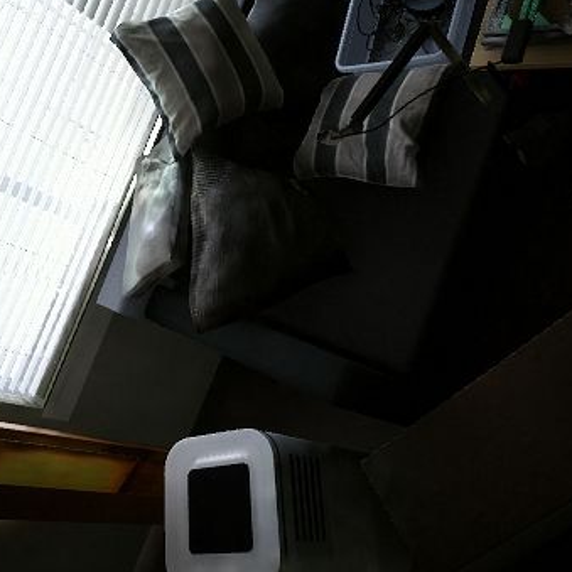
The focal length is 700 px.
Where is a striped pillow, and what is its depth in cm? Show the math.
Pixel: (183, 51)
Edges: (173, 10), (231, 119)
Apparent size = √((231 - 173)² + (119 - 10)²) = 123 px
Real size ≈ 37.2 cm
Depth = focal length × real size / apparent size = 700 × 37.2 / 123 = 211.7 cm
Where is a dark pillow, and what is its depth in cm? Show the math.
Pixel: (233, 205)
Edges: (209, 151), (276, 303)
Apparent size = √((276 - 209)² + (303 - 151)²) = 166 px
Real size ≈ 51.4 cm
Depth = focal length × real size / apparent size = 700 × 51.4 / 166 = 216.7 cm
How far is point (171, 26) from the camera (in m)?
2.094
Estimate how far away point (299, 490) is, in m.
1.818
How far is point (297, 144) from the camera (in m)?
2.473
